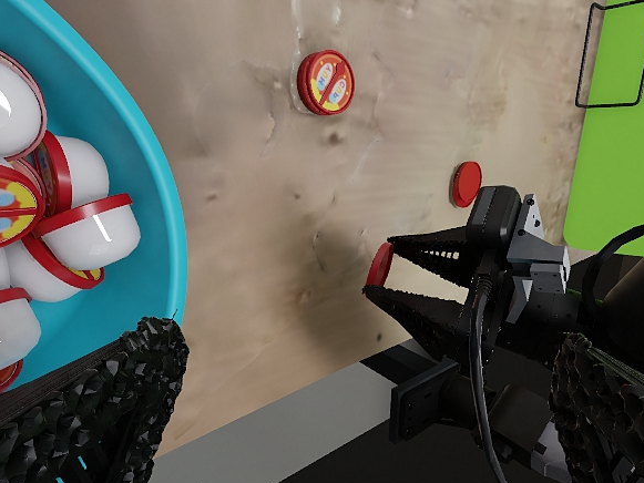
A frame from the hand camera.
How far into the scene is the red lid at pixel 382,263, counting from the camera (metres)?
0.344 meters
How far into the scene is the spot at 61,158, counting from the camera (metres)?
0.206 meters
How far into the scene is the spot at 27,170, counting from the camera (metres)?
0.211 meters
How far into the scene is the spot at 130,276, counting from the camera (metres)?
0.247 meters
How much left-right adjustment before the fingers are lined up with the red lid at pixel 382,263 (metres)?
Right 0.012 meters
How far to the side of the end effector does the spot at 61,158 lie (metres)?
Left 0.157 meters
Is the spot at 27,170 left or right of the robot hand?
Left
Which way to the spot at 130,276 from the tool tip, left or right?
Left
